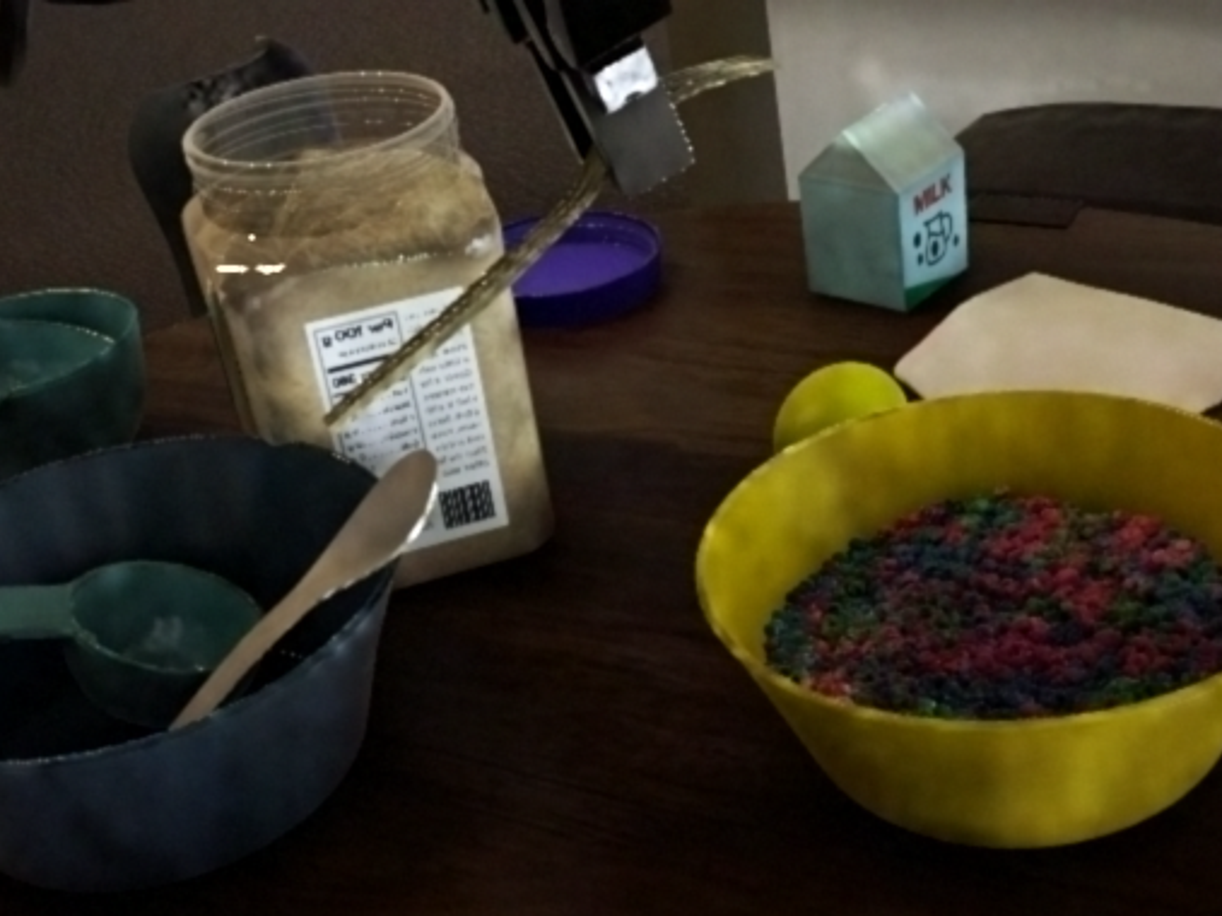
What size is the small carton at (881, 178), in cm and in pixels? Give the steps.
Physical size ≈ 8.2 cm
Opposite edges: (878, 109), (887, 308)
Size in pixels = √((887 - 878)² + (308 - 109)²) = 199 px
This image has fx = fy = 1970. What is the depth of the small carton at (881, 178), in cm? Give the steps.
Depth = focal length · physical size / size in pixels = 1970 · 8.2 / 199 = 81.2 cm
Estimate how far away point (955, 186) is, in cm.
83.0
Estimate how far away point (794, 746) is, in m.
0.584
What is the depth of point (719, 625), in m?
0.523
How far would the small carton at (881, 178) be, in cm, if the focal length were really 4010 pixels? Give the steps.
Depth = focal length · physical size / size in pixels = 4010 · 8.2 / 199 = 165.2 cm
